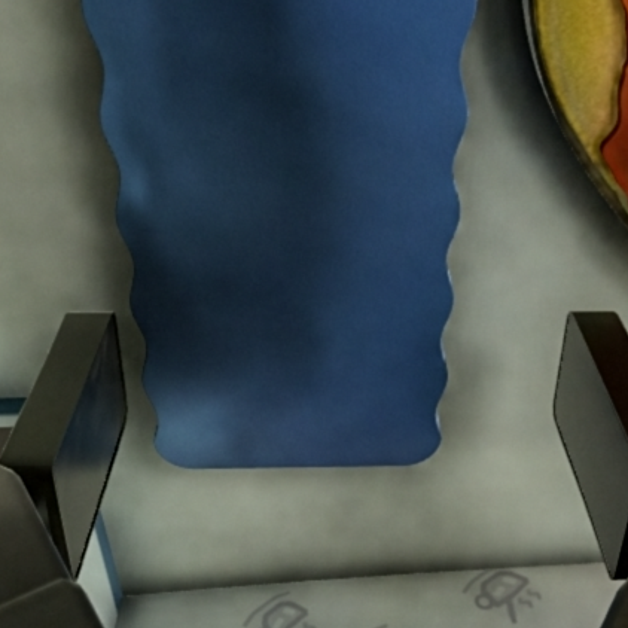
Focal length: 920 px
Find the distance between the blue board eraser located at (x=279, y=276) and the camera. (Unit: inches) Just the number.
5.7
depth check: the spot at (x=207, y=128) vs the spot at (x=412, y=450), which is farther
spot at (x=412, y=450)
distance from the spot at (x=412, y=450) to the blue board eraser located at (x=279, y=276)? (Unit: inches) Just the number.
1.7
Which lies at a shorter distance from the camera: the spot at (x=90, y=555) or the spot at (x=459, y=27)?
spot at (x=459, y=27)
